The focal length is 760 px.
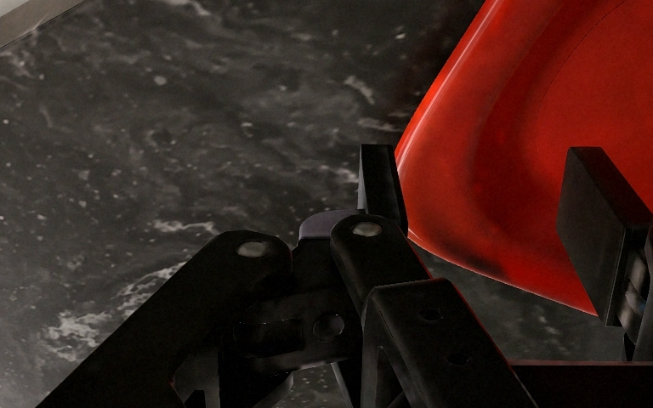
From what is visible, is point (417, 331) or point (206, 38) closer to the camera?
point (417, 331)

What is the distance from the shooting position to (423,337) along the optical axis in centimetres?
9.2

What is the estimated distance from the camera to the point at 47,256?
0.854 ft

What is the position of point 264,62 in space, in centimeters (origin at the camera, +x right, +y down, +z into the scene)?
(-1.8, -4.1, 22.2)

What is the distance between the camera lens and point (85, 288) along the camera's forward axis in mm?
270

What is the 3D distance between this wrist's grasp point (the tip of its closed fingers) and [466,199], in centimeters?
6.6

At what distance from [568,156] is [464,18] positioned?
0.069m

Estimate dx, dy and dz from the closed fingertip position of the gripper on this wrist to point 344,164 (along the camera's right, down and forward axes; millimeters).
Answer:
(-27, -8, 74)

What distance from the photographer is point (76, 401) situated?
0.087 meters

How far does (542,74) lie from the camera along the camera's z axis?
0.226 meters

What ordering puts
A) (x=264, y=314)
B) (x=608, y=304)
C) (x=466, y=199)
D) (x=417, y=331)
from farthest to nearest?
(x=466, y=199) → (x=608, y=304) → (x=264, y=314) → (x=417, y=331)

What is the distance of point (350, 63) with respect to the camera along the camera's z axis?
0.733ft

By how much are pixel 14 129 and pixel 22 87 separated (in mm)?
15

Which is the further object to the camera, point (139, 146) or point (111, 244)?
point (111, 244)

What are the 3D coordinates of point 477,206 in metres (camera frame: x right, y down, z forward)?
(0.047, 0.001, 0.238)

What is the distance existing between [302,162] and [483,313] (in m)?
0.099

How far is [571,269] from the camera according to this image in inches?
10.12

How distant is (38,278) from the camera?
0.873 ft

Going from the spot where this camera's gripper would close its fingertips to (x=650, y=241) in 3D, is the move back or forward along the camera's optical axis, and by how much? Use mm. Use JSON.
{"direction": "back", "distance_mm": 48}

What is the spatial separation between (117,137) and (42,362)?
4.31 inches

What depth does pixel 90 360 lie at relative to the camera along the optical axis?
94 mm

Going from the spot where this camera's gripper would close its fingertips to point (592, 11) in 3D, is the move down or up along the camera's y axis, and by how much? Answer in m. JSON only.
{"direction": "up", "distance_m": 0.050}

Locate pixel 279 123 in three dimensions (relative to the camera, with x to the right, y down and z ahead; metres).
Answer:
(-0.015, -0.025, 0.234)

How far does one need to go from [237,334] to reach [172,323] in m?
0.023

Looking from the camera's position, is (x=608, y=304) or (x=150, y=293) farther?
(x=150, y=293)

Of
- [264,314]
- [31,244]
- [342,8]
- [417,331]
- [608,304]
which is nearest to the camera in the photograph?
[417,331]
